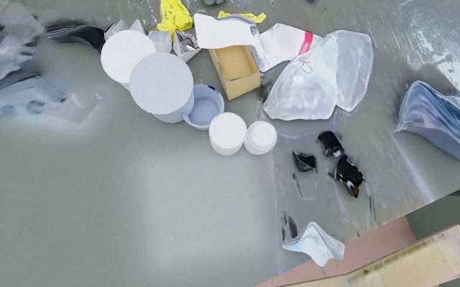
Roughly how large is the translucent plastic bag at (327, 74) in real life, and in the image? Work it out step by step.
Physical size: about 28.9 cm
Edges: (278, 76), (369, 73)
Size in the image = sqrt((369 - 278)^2 + (76 - 73)^2) = 91 px
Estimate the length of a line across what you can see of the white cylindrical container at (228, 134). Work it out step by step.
Physical size: about 9.5 cm
Edges: (209, 125), (243, 142)
Size in the image = sqrt((243 - 209)^2 + (142 - 125)^2) = 38 px
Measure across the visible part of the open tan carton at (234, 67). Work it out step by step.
Physical size: about 11.9 cm
Edges: (218, 74), (255, 60)
Size in the image = sqrt((255 - 218)^2 + (74 - 60)^2) = 40 px
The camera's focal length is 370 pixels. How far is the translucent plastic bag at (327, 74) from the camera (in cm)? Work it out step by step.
Distance = focal length * physical size / size in the image = 370 * 28.9 / 91 = 117.5 cm
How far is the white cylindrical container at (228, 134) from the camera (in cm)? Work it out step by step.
Distance = focal length * physical size / size in the image = 370 * 9.5 / 38 = 92.5 cm
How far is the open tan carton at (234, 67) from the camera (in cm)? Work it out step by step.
Distance = focal length * physical size / size in the image = 370 * 11.9 / 40 = 110.1 cm
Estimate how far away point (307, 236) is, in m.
1.022
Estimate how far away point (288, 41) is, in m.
1.165
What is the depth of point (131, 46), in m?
0.940
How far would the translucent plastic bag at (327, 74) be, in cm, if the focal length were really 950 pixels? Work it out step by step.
Distance = focal length * physical size / size in the image = 950 * 28.9 / 91 = 301.7 cm
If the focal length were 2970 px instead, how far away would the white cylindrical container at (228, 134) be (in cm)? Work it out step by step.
Distance = focal length * physical size / size in the image = 2970 * 9.5 / 38 = 742.5 cm
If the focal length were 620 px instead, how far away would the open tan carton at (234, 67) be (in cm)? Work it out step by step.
Distance = focal length * physical size / size in the image = 620 * 11.9 / 40 = 184.4 cm
